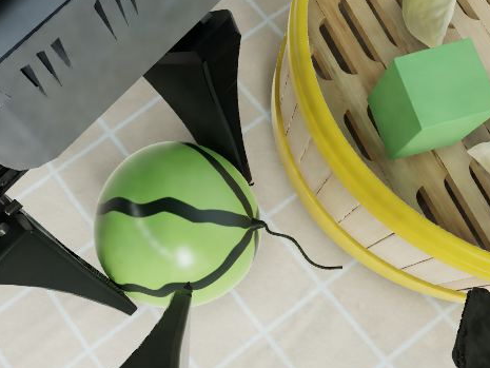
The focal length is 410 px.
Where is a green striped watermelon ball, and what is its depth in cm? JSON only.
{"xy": [168, 223], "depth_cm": 15.1}
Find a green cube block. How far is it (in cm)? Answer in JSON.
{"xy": [414, 110], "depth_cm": 17.1}
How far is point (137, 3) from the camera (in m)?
0.07
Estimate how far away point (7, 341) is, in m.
0.22
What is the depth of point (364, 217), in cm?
18.2
